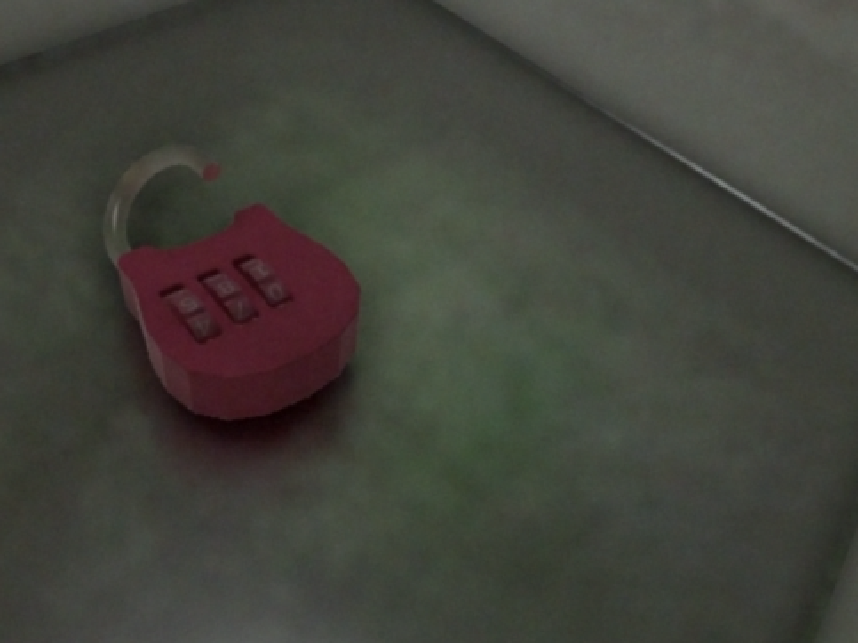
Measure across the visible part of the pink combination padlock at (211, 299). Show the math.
Physical span ≈ 3.1 cm
Endpoints: (155, 371), (277, 216)
Span in the image = √((277 − 155)² + (371 − 216)²) = 197 px
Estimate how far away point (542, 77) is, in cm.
20.0
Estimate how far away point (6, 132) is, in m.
0.144
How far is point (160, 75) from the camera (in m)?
0.165
